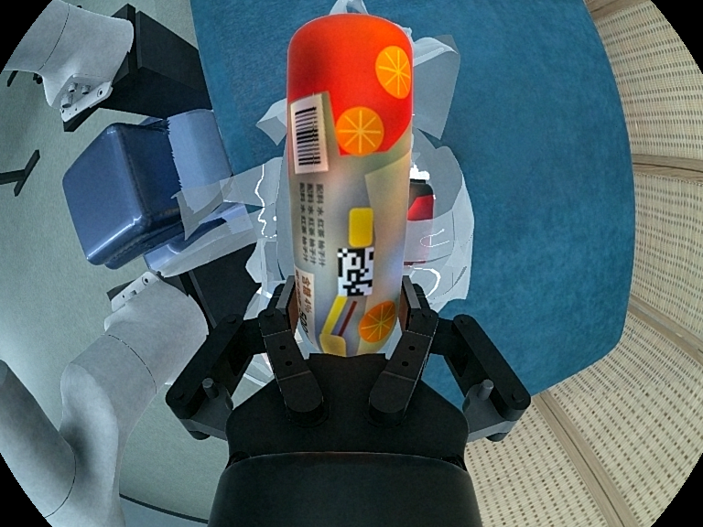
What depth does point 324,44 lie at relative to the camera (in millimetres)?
85

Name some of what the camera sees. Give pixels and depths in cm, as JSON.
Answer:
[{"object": "bottle", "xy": [351, 51], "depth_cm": 8.6}]

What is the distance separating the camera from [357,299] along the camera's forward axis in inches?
5.16

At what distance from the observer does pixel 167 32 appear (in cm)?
32.6

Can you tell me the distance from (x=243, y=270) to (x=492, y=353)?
1.806ft

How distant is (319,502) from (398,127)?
0.410ft

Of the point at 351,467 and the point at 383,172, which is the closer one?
the point at 351,467

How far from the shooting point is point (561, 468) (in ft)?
1.735

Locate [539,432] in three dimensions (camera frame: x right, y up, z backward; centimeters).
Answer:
(68.8, -61.8, -70.5)

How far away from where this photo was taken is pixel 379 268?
0.420ft

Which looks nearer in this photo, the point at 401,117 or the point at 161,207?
the point at 401,117

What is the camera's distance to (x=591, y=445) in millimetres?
503

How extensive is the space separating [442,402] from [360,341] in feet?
0.214

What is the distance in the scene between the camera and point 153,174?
0.366m

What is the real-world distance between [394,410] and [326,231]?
77 mm

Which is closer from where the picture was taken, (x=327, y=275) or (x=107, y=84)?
(x=327, y=275)

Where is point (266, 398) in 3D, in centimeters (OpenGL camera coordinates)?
(-3.0, -4.7, -8.5)

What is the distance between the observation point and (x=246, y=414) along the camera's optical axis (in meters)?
0.078
